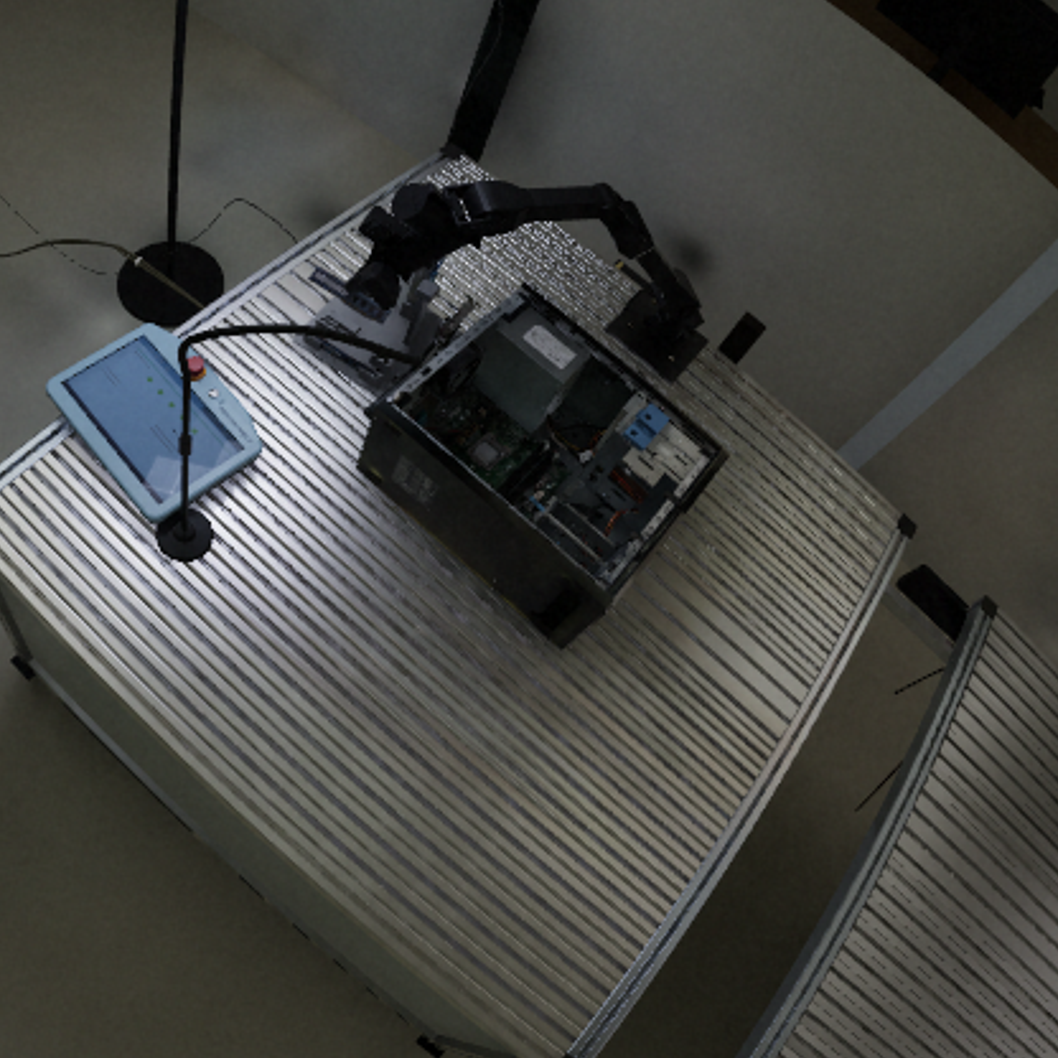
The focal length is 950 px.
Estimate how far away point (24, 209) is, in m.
2.530
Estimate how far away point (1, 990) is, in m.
1.655
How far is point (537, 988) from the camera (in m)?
1.145
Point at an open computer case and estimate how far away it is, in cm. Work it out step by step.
Location: (672, 451)
Edge pixels: (430, 361), (650, 557)
Size in the image = √((650 − 430)² + (557 − 361)²) = 295 px
Physical size ≈ 41.6 cm
Distance from the camera = focal length × physical size ÷ size in the image = 950 × 41.6 ÷ 295 = 134.0 cm
